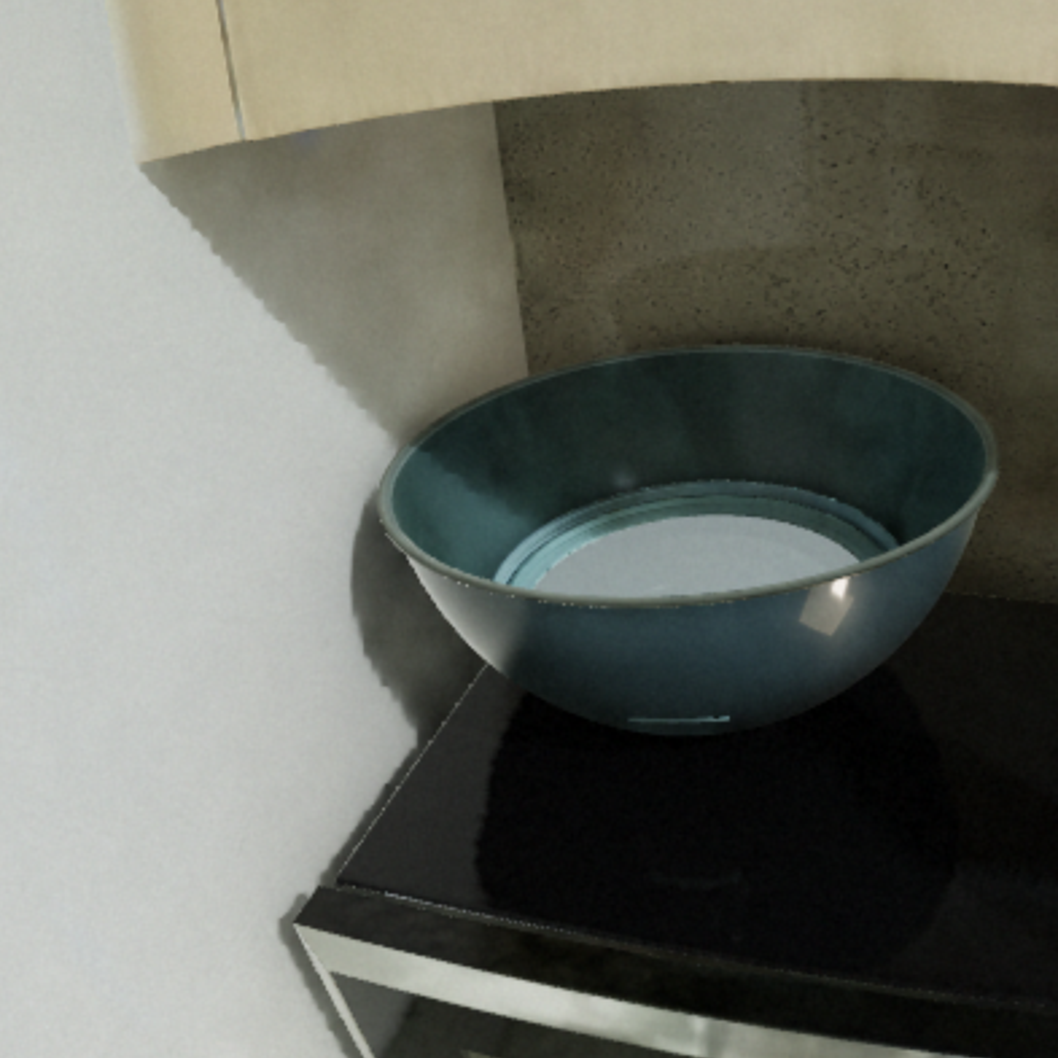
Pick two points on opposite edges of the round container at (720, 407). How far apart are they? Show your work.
True span ≈ 24.4 cm
Edge pixels: (390, 539), (969, 539)
Span in the image = 969 − 390 = 579 px
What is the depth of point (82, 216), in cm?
30.0
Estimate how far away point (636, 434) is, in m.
0.624
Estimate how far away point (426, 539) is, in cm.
51.3
